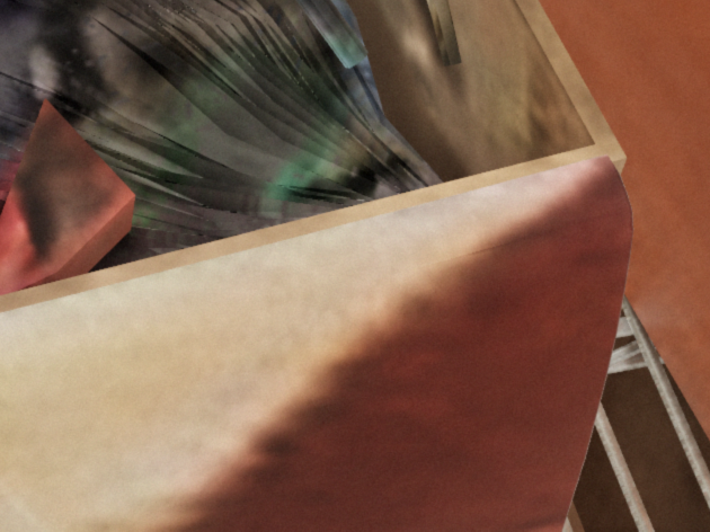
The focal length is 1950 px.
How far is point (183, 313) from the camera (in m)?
0.272
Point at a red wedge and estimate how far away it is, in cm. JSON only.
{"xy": [62, 222], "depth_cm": 30.2}
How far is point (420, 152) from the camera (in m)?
0.362
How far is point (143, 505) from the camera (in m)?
0.287
